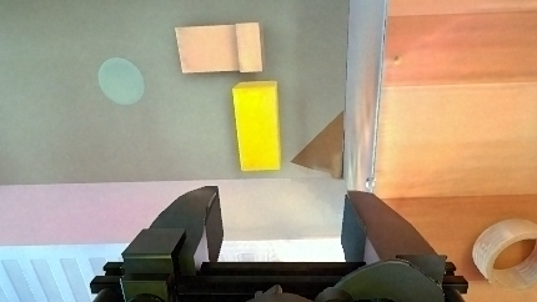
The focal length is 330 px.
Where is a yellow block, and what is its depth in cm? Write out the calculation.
Position in the image: (265, 120)
Edge pixels: (254, 81), (259, 169)
Apparent span = √((259 − 254)² + (169 − 81)²) = 88 px
Physical span ≈ 6.2 cm
Distance = focal length × physical span / apparent span = 330 × 6.2 / 88 = 23.2 cm
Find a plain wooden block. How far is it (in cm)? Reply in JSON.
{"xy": [211, 49], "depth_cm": 22.0}
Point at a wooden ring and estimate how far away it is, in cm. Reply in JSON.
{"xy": [488, 250], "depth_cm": 17.9}
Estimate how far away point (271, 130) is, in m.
0.228
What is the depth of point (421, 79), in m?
0.154
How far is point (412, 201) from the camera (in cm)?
18.1
